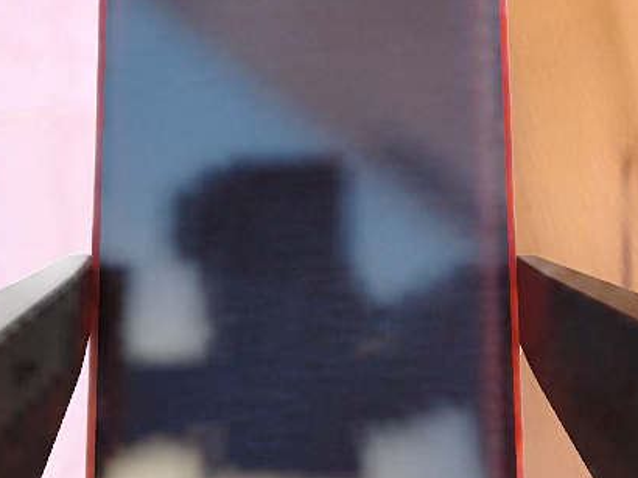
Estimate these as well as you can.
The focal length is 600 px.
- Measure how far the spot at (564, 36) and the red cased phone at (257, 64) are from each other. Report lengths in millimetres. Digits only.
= 112
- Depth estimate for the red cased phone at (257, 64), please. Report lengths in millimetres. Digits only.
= 106
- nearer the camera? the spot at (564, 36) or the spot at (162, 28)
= spot at (162, 28)
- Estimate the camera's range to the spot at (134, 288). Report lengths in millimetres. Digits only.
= 105
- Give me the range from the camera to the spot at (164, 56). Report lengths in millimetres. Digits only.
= 104
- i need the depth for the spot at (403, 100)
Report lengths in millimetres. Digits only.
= 109
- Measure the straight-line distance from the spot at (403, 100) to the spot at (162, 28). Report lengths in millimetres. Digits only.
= 46
